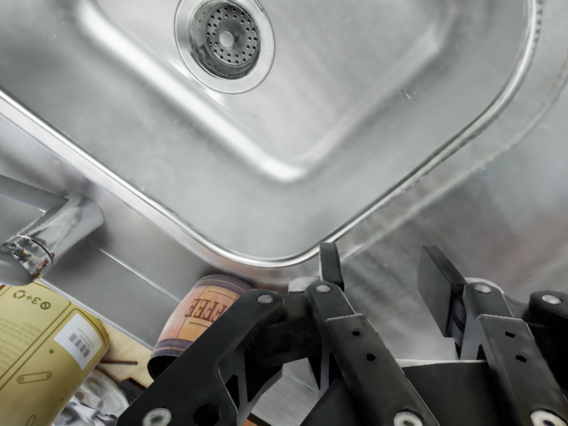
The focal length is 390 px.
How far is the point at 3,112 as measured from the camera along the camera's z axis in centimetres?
37.7

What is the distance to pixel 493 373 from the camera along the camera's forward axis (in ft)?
0.273

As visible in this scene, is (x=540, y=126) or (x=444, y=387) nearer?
(x=444, y=387)

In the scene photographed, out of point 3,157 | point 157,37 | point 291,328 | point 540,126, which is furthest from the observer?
point 157,37

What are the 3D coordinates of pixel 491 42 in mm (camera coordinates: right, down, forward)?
(164, -135, 296)

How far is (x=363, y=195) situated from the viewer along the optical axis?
35.5cm

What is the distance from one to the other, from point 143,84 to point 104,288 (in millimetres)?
242

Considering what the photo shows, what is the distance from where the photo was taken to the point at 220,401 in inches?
3.14

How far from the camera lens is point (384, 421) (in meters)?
0.069

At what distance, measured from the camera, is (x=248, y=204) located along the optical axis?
472 millimetres

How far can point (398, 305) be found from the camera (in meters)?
0.396

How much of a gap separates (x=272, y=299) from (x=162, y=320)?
0.388 meters

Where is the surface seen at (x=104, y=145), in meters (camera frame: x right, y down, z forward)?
(-0.179, -0.068, 0.400)

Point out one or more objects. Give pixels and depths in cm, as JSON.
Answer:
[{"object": "sink strainer", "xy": [223, 50], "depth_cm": 47.2}]

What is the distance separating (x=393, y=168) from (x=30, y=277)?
0.336m

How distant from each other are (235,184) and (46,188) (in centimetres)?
20.1

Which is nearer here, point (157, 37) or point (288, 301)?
point (288, 301)

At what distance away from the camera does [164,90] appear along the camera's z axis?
477 millimetres
